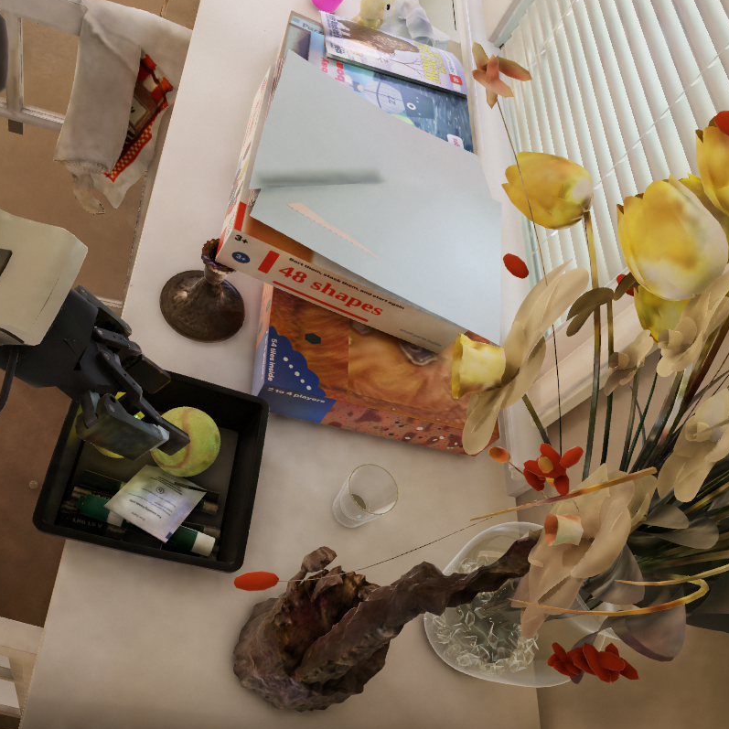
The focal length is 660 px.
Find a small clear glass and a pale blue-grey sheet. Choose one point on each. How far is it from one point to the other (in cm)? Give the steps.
Small clear glass: pixel (368, 492), depth ≈ 66.0 cm
Pale blue-grey sheet: pixel (378, 188), depth ≈ 70.5 cm
Gap in the image plane ≈ 31.7 cm
Depth gap = 70.5 − 66.0 = 4.5 cm
Straight-line distance = √(gap in the image plane² + depth gap²) = √(31.7² + 4.5²) = 32.0 cm
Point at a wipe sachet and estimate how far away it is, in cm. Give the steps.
Pixel: (168, 508)
Opposite edges: (128, 482), (186, 517)
Size in pixels = √((186 − 128)² + (517 − 482)²) = 68 px
Real size ≈ 6.2 cm
Depth = focal length × real size / size in pixels = 660 × 6.2 / 68 = 60.2 cm
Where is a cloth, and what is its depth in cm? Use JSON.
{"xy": [110, 52], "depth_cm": 110.2}
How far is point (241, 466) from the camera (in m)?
0.632
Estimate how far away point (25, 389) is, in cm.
174.0
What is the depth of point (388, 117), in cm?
77.8
